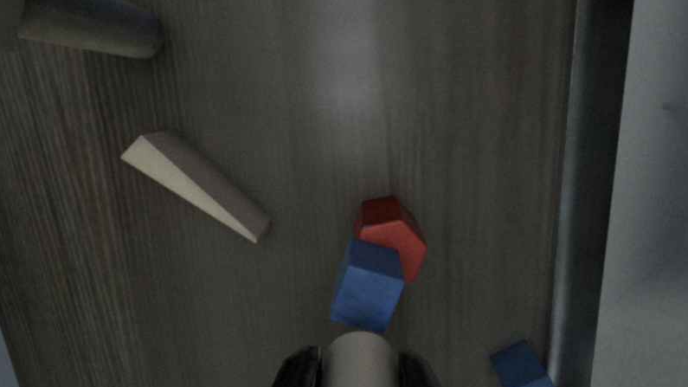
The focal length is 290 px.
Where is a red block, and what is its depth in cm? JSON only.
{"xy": [386, 211], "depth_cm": 17.3}
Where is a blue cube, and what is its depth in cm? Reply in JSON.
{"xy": [356, 298], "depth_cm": 13.6}
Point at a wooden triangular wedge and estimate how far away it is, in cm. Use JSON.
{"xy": [229, 202], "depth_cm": 18.0}
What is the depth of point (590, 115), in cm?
18.0
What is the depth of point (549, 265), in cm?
20.5
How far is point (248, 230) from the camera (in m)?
0.173
